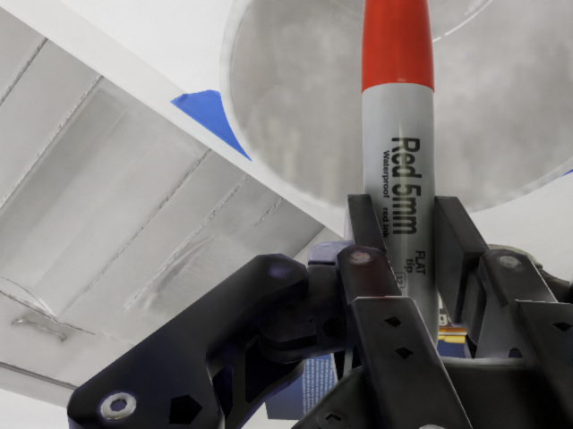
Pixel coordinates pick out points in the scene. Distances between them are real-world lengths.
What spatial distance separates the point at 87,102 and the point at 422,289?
0.295 meters

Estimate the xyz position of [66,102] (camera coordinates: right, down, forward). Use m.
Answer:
(-0.145, -0.074, 0.375)

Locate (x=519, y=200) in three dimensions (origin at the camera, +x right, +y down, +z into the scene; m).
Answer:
(0.137, -0.008, 0.335)

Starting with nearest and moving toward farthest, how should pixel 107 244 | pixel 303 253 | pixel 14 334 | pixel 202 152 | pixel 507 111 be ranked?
pixel 507 111 → pixel 202 152 → pixel 107 244 → pixel 303 253 → pixel 14 334

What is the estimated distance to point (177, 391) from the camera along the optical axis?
8.9cm

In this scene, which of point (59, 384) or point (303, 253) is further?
point (59, 384)

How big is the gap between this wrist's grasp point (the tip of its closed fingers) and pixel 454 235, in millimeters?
30

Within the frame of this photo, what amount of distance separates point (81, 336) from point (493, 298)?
1.229 meters

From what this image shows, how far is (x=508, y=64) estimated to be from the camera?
22.0cm

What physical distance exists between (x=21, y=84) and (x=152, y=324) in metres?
0.233

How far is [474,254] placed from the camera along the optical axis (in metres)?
0.136

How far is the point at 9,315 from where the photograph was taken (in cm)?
112.9

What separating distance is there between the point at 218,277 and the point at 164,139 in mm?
145

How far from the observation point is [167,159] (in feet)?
1.392

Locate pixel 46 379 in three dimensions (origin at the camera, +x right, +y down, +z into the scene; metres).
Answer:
(-0.479, 0.329, 1.136)

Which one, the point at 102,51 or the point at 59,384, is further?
the point at 59,384

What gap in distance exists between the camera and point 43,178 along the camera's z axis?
0.407 m

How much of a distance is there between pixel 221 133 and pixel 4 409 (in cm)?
110.6

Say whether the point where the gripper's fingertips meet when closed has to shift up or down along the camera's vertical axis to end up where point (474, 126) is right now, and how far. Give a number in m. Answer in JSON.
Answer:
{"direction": "up", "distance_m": 0.037}

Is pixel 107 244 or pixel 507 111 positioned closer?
pixel 507 111

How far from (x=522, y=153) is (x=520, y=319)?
0.114 meters

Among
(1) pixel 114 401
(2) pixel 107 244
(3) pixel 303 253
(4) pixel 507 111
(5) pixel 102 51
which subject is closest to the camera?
(1) pixel 114 401

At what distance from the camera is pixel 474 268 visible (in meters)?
0.135

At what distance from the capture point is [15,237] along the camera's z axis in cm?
43.3

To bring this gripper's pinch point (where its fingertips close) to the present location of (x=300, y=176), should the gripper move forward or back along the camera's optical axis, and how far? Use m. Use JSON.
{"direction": "forward", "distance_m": 0.029}

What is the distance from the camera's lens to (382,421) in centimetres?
8.1

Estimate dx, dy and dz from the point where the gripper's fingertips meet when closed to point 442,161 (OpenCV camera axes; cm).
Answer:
(2.6, -2.3, 4.6)
